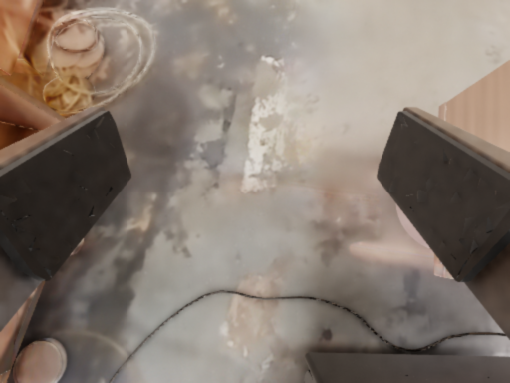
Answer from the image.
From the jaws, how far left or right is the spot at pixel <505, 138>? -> Right: 354 millimeters
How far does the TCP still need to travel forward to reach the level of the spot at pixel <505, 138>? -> 249 millimeters
